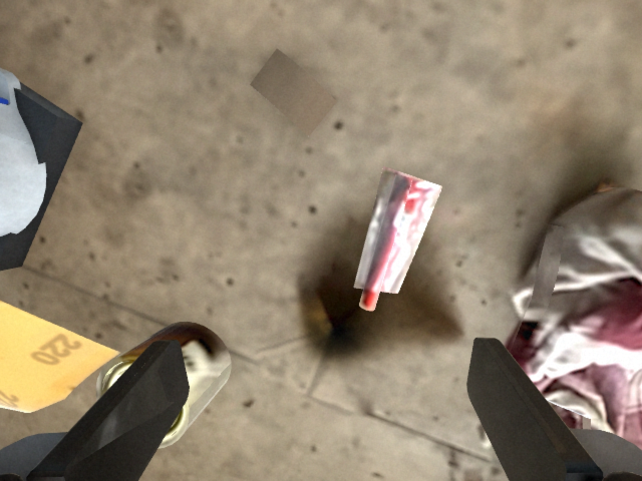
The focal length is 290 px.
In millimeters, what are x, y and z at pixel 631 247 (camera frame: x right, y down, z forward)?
(221, 4, 189)

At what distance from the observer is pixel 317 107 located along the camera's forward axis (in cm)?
25.0

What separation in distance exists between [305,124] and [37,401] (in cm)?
38.2

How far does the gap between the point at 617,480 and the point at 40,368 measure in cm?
41.5

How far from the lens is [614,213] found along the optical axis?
197mm

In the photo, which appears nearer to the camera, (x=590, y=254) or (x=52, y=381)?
(x=590, y=254)

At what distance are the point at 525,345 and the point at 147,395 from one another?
0.279 meters

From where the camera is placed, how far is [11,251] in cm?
31.7

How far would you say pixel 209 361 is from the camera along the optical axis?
27.9 cm

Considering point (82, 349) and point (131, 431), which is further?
point (82, 349)

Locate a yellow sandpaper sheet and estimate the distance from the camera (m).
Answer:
(51,364), 0.304 m

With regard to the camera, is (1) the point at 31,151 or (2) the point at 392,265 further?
(1) the point at 31,151

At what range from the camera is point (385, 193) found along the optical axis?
249 millimetres

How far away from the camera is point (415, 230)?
0.817 ft

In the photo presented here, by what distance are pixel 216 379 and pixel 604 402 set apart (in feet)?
1.130

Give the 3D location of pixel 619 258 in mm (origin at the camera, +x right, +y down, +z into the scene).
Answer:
(214, 12, 191)

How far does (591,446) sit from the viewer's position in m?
0.051

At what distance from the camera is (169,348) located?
0.277 ft
